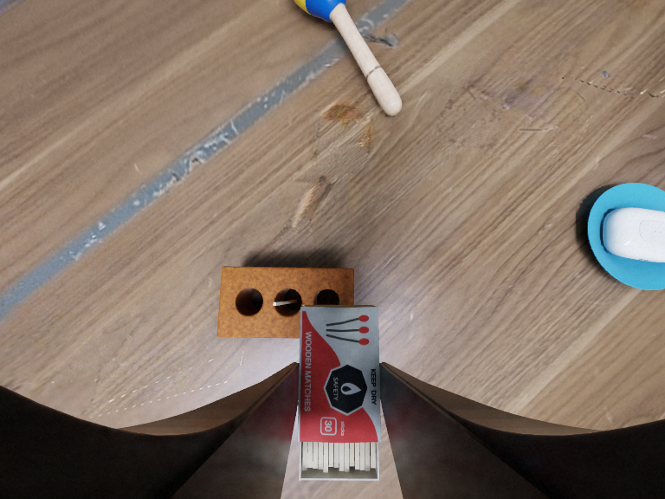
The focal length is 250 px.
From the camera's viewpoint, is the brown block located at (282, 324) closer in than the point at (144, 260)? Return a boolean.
true

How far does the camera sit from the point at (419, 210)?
approximately 9.2 inches

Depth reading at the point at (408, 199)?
approximately 9.2 inches

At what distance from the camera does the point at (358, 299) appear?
approximately 8.7 inches

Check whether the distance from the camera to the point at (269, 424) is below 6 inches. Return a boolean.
true

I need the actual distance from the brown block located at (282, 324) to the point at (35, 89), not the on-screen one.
approximately 13.6 inches

